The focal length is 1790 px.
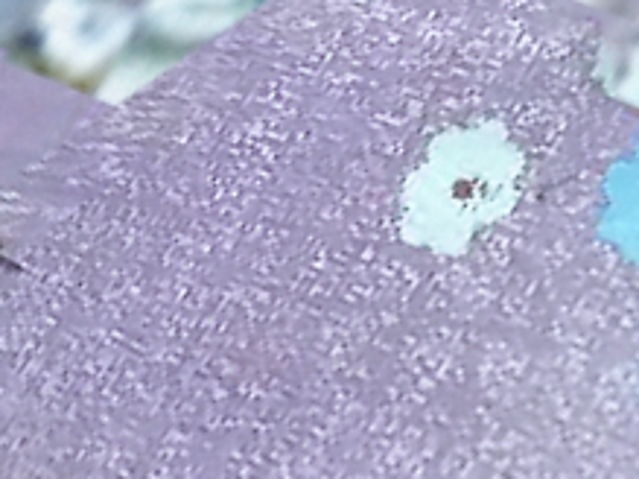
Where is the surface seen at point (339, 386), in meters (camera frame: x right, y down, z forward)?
(0.003, 0.021, 0.260)

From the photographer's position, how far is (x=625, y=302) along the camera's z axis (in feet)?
0.807

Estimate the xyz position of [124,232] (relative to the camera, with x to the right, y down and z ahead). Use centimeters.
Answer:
(-3.2, -0.1, 29.5)

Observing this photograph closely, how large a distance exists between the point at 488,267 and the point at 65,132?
9.0 centimetres

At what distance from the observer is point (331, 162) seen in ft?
0.927

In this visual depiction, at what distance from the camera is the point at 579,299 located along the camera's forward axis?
24.9 cm

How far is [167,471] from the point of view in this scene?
266mm

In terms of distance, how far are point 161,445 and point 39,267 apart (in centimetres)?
4.7

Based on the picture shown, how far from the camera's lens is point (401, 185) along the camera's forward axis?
0.898 feet

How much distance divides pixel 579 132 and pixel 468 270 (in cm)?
2.7

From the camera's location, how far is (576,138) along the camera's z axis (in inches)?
10.38

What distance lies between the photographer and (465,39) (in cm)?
28.2

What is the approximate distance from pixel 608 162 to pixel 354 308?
0.142 feet

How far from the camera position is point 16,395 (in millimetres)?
287

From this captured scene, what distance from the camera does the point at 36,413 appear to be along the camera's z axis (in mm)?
283

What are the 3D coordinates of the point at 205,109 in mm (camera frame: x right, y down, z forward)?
(-19, -22, 301)

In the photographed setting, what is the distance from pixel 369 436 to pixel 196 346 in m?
0.036
